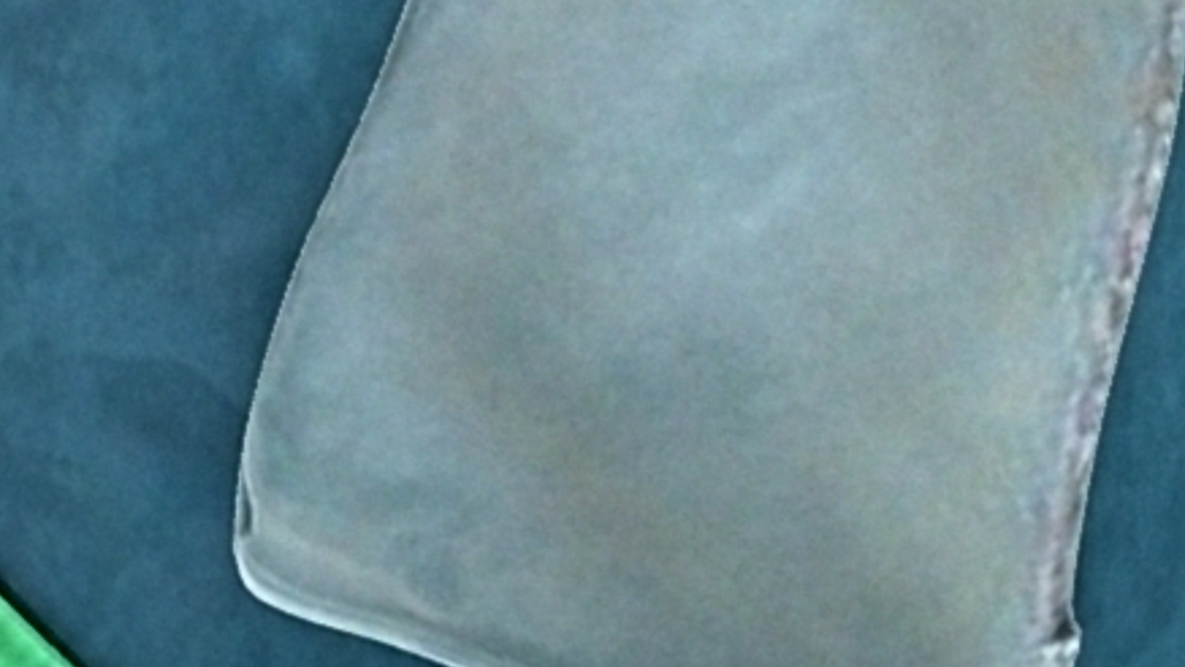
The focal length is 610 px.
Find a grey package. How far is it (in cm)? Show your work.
Pixel: (725, 272)
Endpoints: (396, 29), (1149, 232)
Size in the image = √((1149 − 396)² + (232 − 29)²) = 780 px
Actual size ≈ 17.0 cm
Depth = focal length × actual size / size in the image = 610 × 17.0 / 780 = 13.3 cm
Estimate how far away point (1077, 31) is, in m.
0.13
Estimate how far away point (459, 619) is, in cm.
13.3
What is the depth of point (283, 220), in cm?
15.2
